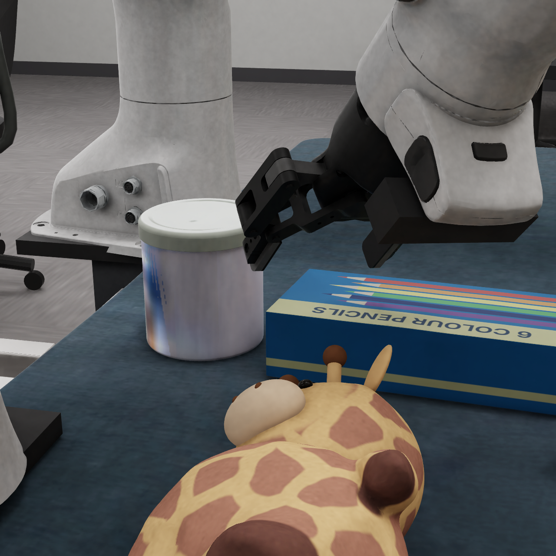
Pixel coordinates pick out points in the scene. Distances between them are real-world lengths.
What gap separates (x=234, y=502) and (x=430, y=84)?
0.237 m

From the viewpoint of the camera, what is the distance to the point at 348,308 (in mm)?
707

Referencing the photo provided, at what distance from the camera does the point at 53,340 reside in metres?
2.611

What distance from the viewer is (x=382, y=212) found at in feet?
1.700

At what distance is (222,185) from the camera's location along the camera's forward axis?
0.971 m

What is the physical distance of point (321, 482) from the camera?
1.246 ft

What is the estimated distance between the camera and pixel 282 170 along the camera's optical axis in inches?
22.59

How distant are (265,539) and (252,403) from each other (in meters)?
0.140

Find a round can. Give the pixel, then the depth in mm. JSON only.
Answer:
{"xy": [196, 318], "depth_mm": 729}

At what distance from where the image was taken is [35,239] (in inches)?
38.60

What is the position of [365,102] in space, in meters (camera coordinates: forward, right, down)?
(0.533, 0.047, -0.094)

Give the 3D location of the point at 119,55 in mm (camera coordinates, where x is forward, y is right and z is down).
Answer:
(944, -151, -212)

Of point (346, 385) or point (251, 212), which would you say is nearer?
point (346, 385)

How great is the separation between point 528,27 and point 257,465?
0.235 metres

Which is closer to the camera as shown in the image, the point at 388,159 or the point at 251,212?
the point at 388,159

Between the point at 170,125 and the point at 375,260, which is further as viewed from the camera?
the point at 170,125

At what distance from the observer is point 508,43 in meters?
0.465

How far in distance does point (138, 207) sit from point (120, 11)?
0.601ft
